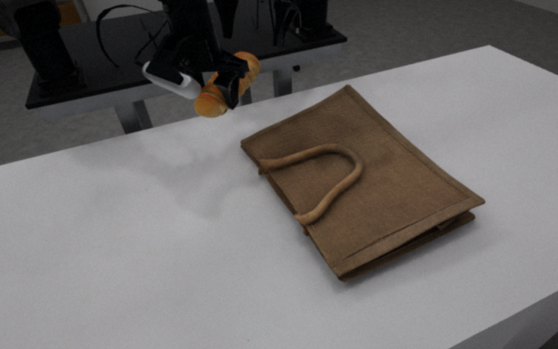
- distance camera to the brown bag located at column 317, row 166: 60 cm
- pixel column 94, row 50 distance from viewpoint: 88 cm
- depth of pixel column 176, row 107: 226 cm
